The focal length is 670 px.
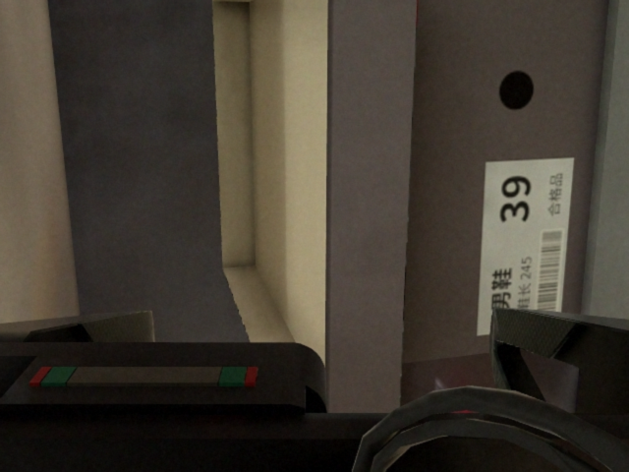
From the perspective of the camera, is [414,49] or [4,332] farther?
[414,49]

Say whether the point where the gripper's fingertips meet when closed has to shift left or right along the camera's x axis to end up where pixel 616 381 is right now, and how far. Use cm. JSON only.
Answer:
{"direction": "right", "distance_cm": 5.2}

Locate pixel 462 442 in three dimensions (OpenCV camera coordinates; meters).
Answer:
(0.019, 0.027, 0.088)

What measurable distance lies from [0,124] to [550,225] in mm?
396

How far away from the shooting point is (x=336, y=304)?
23.9 cm

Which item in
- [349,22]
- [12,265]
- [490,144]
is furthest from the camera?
[12,265]

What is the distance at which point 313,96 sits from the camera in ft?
1.141

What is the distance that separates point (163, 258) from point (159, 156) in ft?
0.467

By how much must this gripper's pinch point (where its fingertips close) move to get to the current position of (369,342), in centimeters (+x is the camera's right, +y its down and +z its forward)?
(1.7, 1.1, 5.5)

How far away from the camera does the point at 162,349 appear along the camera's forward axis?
0.109m

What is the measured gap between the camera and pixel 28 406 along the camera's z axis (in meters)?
0.093

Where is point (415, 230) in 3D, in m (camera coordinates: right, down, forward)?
(0.045, -0.002, 0.300)

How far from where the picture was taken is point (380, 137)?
0.740ft

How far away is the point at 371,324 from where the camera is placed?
24.5 cm

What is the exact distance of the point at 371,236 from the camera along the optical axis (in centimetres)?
23.5

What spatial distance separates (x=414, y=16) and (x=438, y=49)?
0.228 feet

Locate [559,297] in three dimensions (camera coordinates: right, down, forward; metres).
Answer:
(0.121, 0.030, 0.328)

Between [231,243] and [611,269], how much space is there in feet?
1.071

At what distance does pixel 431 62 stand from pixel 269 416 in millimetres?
222

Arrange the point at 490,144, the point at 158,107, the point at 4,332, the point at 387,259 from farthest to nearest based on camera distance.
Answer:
the point at 158,107, the point at 490,144, the point at 387,259, the point at 4,332

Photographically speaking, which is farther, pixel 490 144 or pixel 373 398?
pixel 490 144

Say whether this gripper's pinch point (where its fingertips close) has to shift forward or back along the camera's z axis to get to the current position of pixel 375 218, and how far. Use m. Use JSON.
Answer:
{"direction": "forward", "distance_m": 0.041}

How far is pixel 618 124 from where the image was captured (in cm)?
30.6

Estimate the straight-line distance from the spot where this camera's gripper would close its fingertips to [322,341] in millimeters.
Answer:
174

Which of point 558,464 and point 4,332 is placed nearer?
point 558,464

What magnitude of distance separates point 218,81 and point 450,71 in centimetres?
28.2

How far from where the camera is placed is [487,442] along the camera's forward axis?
88mm
